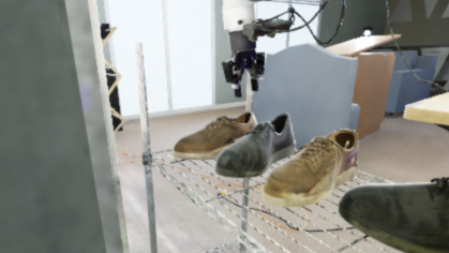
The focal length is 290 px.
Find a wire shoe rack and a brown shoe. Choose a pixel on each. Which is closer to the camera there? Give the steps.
Wire shoe rack: pixel (151, 212), depth ≈ 89.6 cm
Brown shoe: pixel (330, 164), depth ≈ 55.2 cm
Compare the depths: 55.2 < 89.6
Closer: brown shoe
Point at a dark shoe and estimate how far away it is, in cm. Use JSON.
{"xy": [436, 232], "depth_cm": 37.7}
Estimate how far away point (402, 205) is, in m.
0.400
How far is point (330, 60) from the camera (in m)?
2.032
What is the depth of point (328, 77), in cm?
207.3
